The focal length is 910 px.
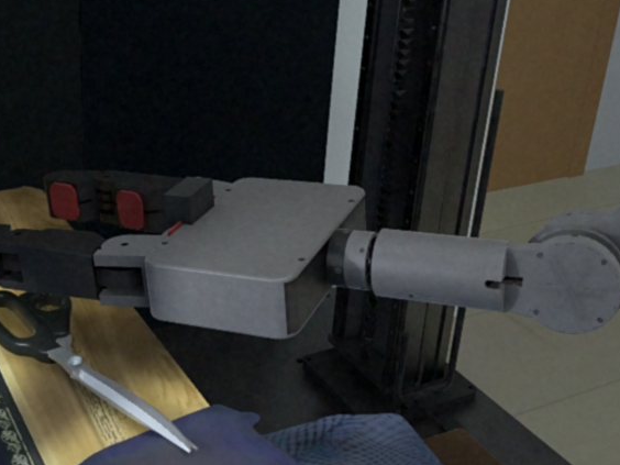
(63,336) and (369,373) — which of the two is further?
(369,373)

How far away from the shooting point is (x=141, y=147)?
156.7 cm

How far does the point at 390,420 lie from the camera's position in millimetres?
917

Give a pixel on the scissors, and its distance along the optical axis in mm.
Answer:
(29,310), 716 mm

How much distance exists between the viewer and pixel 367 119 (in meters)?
1.173

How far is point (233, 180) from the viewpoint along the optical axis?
1.712m

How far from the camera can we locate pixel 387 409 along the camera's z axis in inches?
49.14

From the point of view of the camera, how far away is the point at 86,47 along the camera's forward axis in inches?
56.29

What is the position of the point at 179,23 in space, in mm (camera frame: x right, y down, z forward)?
(-220, -354, 1508)

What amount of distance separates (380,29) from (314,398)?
511 millimetres

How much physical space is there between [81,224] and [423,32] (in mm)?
748

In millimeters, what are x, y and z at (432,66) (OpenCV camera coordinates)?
(136, -187, 1034)

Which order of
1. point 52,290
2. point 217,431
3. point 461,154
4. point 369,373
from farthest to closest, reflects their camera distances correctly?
point 369,373, point 461,154, point 52,290, point 217,431

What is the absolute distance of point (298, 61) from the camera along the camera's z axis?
1681 mm

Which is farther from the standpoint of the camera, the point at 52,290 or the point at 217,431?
the point at 52,290

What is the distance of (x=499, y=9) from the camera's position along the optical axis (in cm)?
108.7

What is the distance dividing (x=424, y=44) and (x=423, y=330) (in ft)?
1.243
